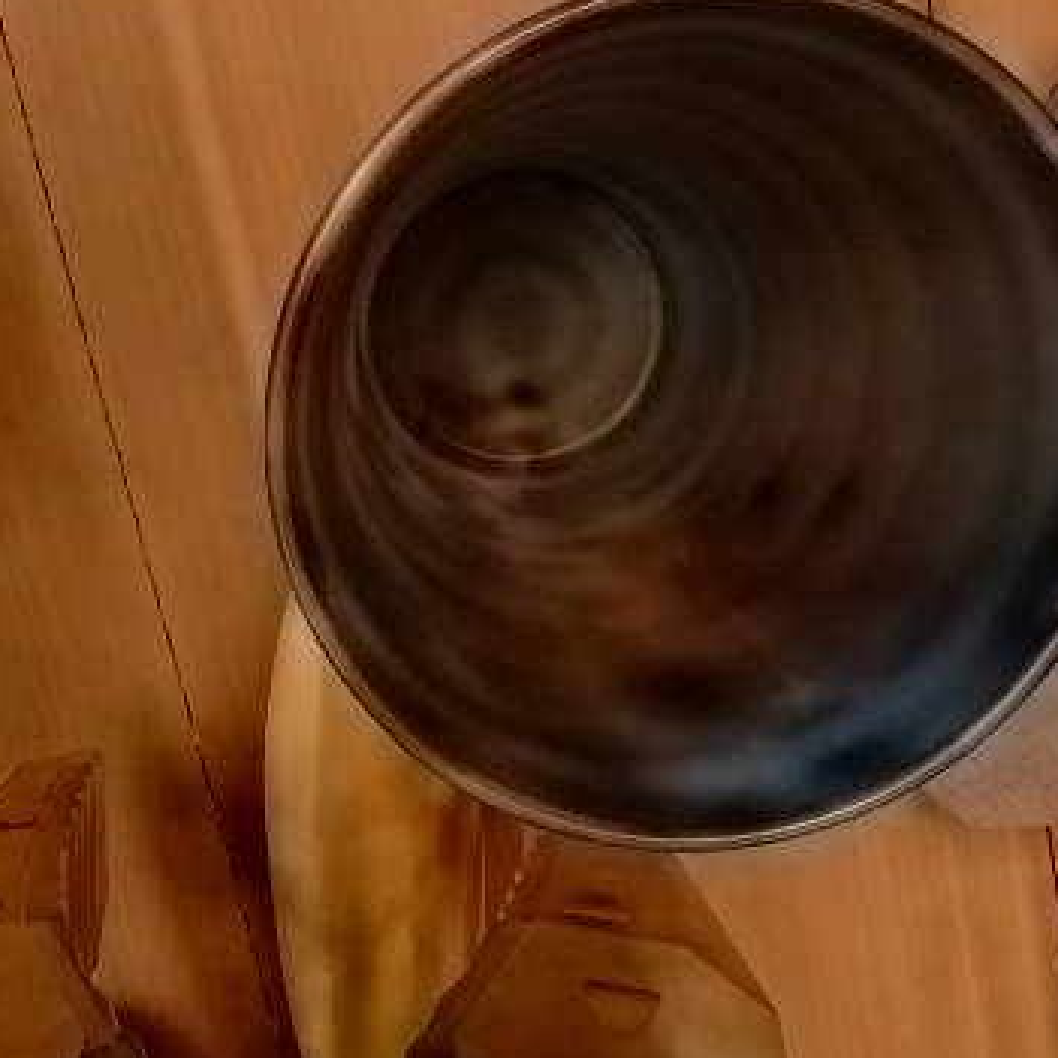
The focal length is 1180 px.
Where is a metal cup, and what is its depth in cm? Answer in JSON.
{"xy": [595, 308], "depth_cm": 19.5}
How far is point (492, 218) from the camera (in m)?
0.192
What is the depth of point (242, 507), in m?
0.201
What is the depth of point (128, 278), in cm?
19.4
